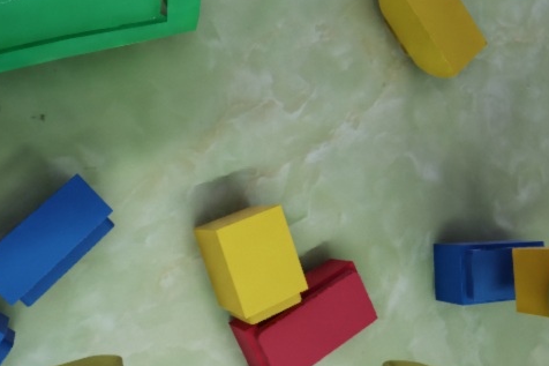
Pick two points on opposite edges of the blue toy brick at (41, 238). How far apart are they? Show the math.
Physical span ≈ 2.4 cm
Endpoints: (24, 220), (70, 268)
Apparent span = √((70 - 24)² + (268 - 220)²) = 66 px
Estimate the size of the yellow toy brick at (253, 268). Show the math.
Physical span ≈ 4.9 cm
Endpoints: (234, 212), (270, 316)
Apparent span = √((270 - 234)² + (316 - 212)²) = 110 px
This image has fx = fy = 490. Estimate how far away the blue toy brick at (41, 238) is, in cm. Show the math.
Depth = focal length · physical span / apparent span = 490 · 2.4 / 66 = 17.8 cm
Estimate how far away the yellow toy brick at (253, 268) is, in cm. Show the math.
Depth = focal length · physical span / apparent span = 490 · 4.9 / 110 = 21.8 cm
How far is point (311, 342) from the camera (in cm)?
21.9
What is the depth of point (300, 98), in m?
0.253
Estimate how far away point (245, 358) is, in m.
0.233
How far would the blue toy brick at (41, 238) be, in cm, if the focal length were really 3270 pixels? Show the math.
Depth = focal length · physical span / apparent span = 3270 · 2.4 / 66 = 118.9 cm
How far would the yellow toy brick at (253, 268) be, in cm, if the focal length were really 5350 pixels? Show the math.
Depth = focal length · physical span / apparent span = 5350 · 4.9 / 110 = 238.3 cm
